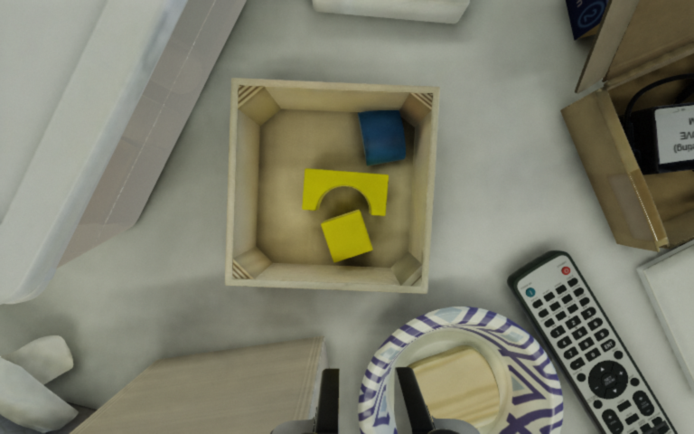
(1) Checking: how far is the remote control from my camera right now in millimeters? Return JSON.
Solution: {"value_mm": 279}
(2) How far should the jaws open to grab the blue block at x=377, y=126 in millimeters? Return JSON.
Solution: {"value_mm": 31}
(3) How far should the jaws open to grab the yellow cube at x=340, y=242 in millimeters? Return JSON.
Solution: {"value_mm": 30}
